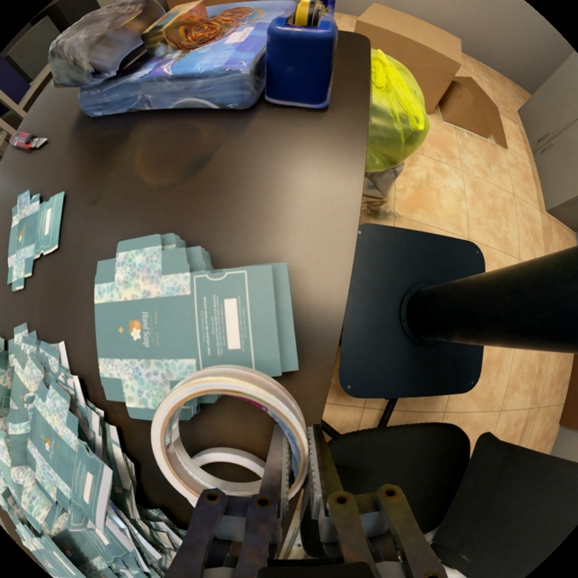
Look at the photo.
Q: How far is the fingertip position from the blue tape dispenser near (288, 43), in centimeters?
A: 32.1
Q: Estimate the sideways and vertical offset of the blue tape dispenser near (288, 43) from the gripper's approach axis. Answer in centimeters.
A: left 0.5, up 31.5
